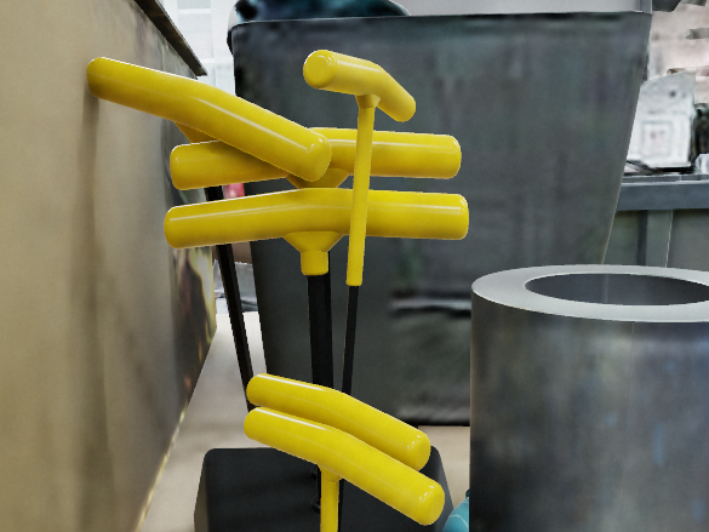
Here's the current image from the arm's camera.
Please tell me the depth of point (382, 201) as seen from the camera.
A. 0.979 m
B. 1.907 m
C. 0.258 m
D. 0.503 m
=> C
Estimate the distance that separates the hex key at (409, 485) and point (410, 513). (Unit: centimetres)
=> 0.7 cm
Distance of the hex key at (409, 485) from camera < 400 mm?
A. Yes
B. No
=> A
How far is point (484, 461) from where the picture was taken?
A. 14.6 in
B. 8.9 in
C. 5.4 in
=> B
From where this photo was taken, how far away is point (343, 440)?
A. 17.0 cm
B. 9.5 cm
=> A
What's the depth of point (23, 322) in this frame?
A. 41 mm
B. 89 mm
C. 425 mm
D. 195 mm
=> D
